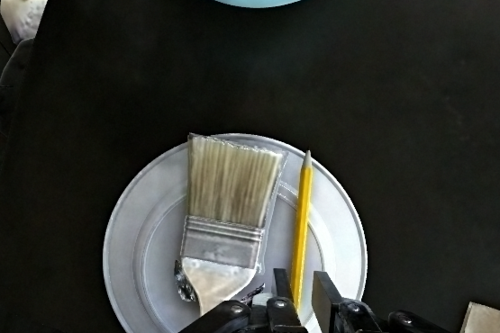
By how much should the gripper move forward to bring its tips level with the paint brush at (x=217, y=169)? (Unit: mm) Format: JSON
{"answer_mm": 15}
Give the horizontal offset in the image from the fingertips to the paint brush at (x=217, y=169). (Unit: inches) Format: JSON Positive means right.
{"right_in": -1.9}
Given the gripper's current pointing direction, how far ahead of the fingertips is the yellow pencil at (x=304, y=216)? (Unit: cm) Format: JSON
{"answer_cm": 2.0}
